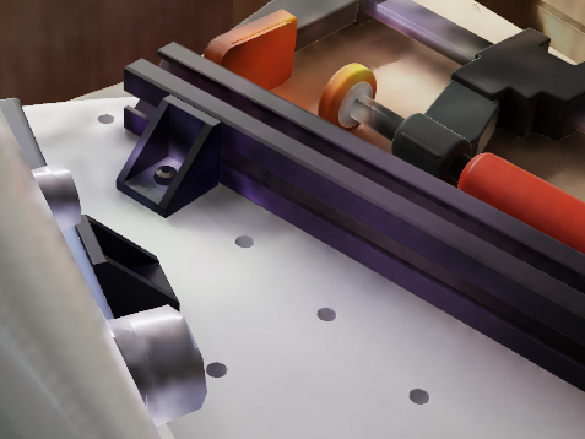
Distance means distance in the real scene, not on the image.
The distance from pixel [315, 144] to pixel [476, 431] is 0.113 m.
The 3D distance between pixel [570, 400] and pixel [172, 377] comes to 0.155 m.
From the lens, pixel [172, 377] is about 0.253 m away.
